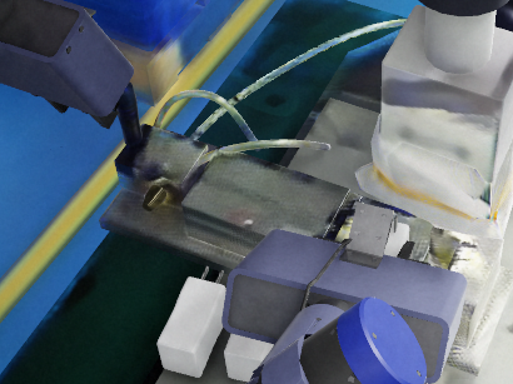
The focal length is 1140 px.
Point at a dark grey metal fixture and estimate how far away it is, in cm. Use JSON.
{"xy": [173, 217], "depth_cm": 98.7}
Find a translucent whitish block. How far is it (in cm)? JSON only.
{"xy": [424, 173], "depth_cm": 77.3}
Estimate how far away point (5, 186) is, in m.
2.202
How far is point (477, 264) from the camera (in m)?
0.908
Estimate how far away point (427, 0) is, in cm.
66.9
